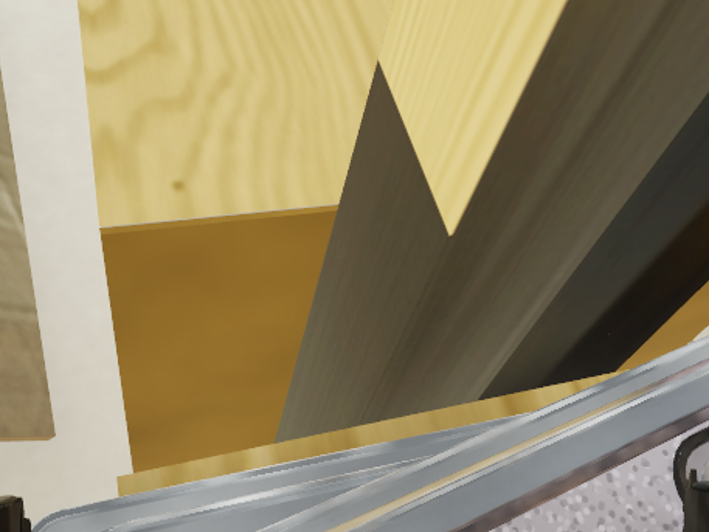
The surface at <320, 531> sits 0.131 m from the camera.
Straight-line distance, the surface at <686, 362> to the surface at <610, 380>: 0.022 m.
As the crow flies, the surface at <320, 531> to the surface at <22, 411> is 0.234 m.
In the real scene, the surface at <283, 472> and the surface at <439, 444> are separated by 0.033 m, point to point.
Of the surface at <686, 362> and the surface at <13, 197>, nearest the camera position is the surface at <686, 362>.
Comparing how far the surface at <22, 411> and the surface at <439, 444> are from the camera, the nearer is the surface at <439, 444>.
